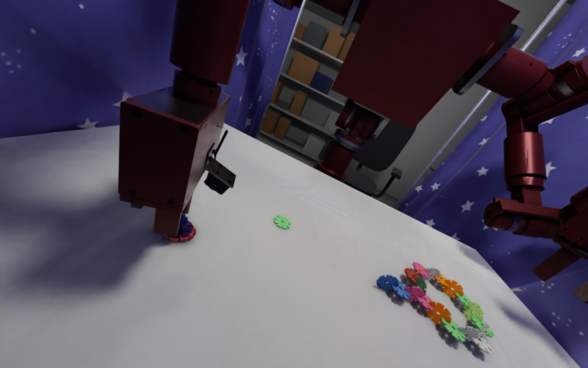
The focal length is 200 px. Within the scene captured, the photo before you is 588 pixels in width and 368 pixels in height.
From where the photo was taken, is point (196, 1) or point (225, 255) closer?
point (196, 1)

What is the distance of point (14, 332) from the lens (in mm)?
137

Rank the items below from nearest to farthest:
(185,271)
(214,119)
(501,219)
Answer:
(214,119)
(185,271)
(501,219)

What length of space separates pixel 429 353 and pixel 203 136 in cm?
37.0

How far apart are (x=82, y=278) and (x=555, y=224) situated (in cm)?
83.1

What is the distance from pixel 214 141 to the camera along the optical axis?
0.746 ft

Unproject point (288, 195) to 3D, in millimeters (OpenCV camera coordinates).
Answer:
(-13, 25, 450)

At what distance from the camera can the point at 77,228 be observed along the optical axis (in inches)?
8.25

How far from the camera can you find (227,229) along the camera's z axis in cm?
29.3

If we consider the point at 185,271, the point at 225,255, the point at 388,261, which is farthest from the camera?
the point at 388,261

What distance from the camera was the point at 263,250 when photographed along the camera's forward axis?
0.288 m

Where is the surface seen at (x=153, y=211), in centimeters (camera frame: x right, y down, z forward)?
(-18.7, 3.7, 26.6)

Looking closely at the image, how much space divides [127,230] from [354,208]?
0.472 metres

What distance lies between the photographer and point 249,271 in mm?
251

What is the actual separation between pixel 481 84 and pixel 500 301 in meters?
0.543

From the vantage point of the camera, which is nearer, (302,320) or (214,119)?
(214,119)

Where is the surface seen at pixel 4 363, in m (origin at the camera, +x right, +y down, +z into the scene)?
(-0.182, 0.113, 0.125)

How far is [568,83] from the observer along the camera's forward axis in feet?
1.531

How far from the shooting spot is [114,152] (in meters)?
0.328

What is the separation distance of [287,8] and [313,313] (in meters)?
0.762

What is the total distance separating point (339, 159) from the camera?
0.765 meters

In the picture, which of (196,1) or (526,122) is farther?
(526,122)

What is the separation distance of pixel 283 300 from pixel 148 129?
220mm
